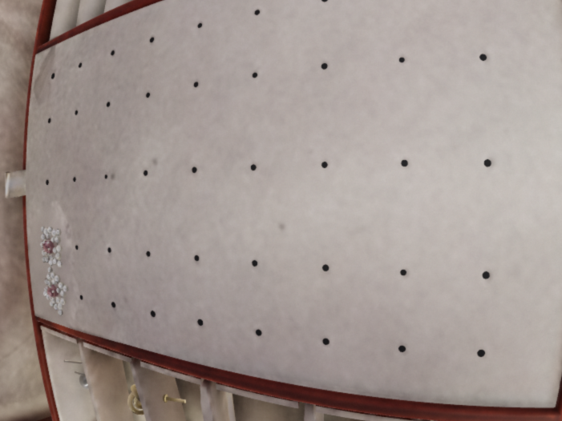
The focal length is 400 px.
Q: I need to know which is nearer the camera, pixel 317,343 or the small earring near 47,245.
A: Pixel 317,343
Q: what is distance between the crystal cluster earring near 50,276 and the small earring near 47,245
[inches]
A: 0.4 in
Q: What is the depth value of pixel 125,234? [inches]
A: 3.7 in
